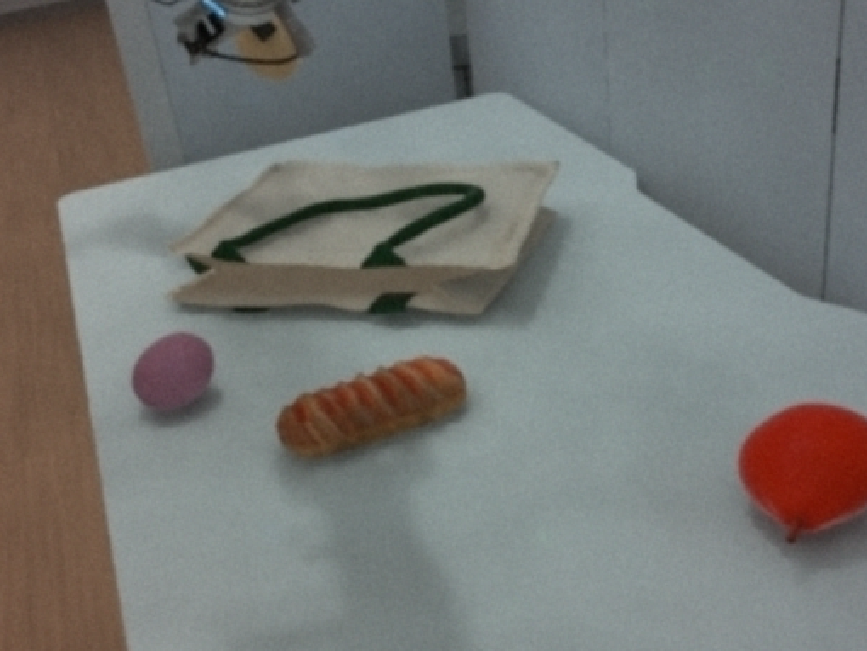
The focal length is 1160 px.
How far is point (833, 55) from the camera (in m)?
0.86
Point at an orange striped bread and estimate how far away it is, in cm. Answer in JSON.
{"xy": [332, 413], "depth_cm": 83.7}
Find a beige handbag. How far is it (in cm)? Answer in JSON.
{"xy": [351, 211], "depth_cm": 109.6}
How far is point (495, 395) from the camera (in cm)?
88.4
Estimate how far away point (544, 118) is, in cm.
142.0
